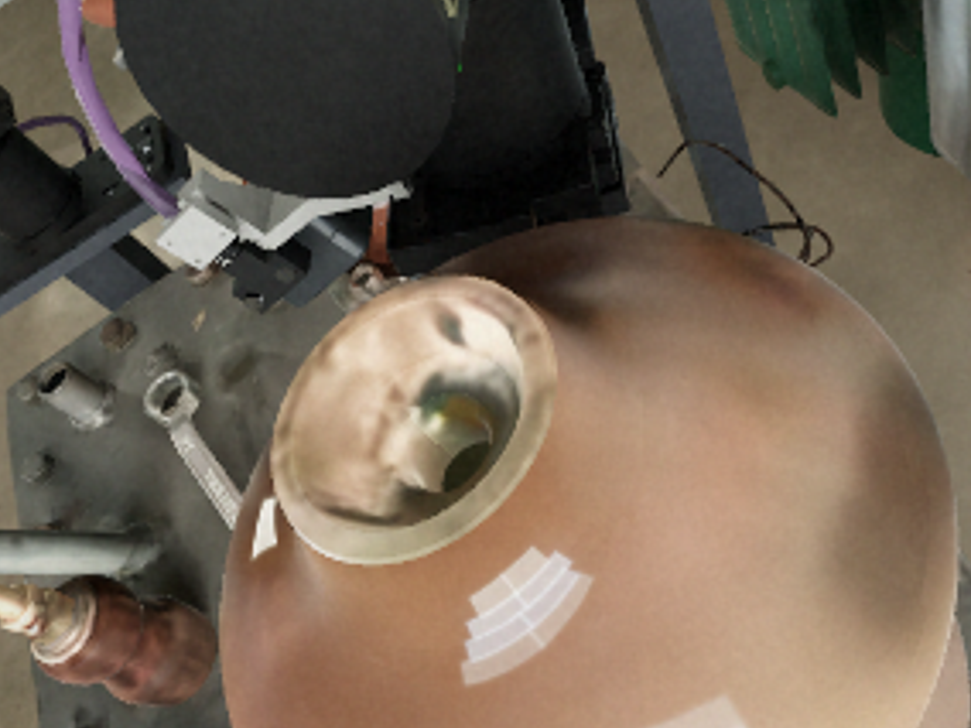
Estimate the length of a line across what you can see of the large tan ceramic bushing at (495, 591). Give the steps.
True size ~ 11.2 cm
Edges: (222, 598), (956, 581)
Size in pixels = sqrt((956 - 222)**2 + (598 - 581)**2) = 734 px
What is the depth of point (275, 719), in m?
0.140
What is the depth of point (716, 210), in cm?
83.8
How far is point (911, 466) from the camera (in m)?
0.128
